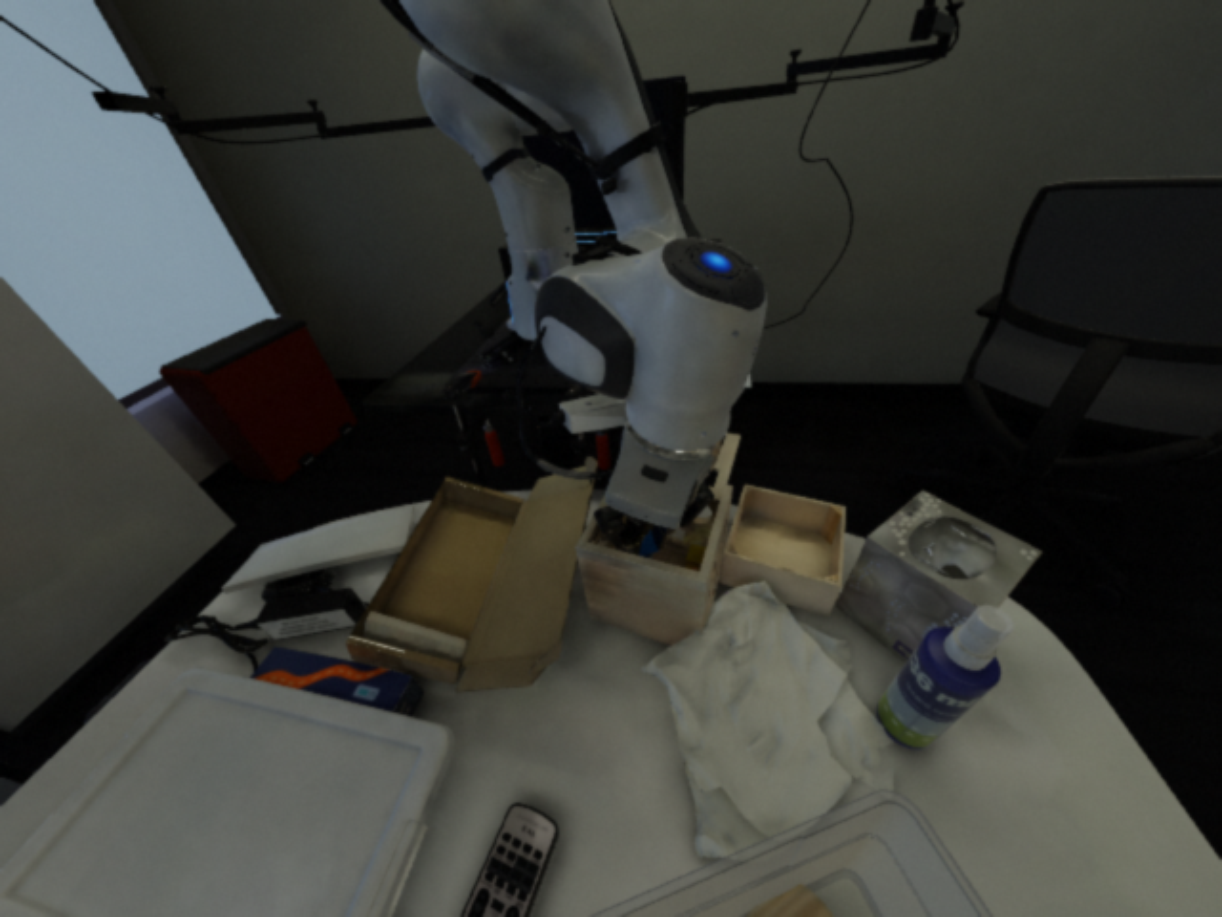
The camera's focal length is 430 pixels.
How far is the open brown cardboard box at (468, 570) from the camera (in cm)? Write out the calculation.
Physical size ≈ 27.0 cm
Edge pixels: (446, 681), (485, 487)
Apparent size = √((485 − 446)² + (681 − 487)²) = 198 px
Distance = focal length × physical size ÷ apparent size = 430 × 27.0 ÷ 198 = 58.6 cm
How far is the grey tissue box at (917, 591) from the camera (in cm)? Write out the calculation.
Physical size ≈ 16.8 cm
Edge pixels: (878, 641), (975, 518)
Apparent size = √((975 − 878)² + (641 − 518)²) = 157 px
Distance = focal length × physical size ÷ apparent size = 430 × 16.8 ÷ 157 = 46.0 cm
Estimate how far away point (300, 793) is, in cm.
38.4
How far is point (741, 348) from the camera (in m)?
0.276
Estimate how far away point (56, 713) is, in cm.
127.7
